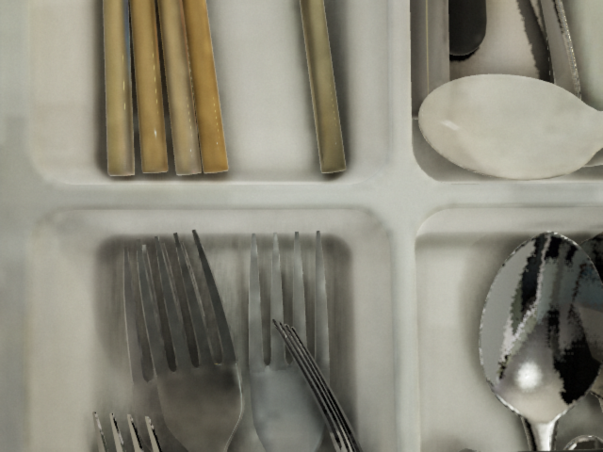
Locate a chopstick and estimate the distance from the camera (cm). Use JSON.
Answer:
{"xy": [121, 36], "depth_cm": 18.5}

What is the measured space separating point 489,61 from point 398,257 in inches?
3.20

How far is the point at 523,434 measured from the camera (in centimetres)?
19.4

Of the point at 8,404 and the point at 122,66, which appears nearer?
the point at 8,404

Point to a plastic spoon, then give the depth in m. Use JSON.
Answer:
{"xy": [530, 146], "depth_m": 0.171}

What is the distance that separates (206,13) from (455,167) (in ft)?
0.297

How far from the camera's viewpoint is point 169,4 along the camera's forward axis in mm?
186

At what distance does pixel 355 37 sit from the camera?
0.604ft

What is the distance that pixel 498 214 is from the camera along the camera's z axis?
164mm

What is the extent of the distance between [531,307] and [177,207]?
0.364 feet

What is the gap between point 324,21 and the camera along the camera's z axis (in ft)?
0.624

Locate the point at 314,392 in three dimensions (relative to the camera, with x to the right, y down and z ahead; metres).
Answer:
(0.004, 0.049, 0.184)

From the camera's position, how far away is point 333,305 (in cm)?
19.3

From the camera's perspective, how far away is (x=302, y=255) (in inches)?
7.60

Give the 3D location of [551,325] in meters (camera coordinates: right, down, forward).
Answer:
(0.076, 0.030, 0.190)

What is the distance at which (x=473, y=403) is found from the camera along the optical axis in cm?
19.4

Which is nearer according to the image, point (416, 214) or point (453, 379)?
point (416, 214)

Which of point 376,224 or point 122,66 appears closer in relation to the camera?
point 376,224

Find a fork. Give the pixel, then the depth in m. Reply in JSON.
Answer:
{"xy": [303, 427], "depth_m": 0.188}

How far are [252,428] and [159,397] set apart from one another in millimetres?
30
